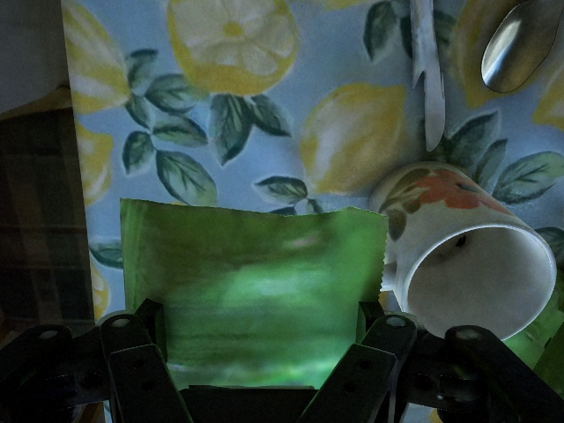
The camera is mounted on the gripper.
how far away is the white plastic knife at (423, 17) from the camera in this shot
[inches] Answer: 10.5 in
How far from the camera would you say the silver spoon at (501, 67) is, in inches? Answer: 10.7 in
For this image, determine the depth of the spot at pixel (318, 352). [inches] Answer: 6.0 in
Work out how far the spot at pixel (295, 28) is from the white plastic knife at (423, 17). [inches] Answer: 3.1 in
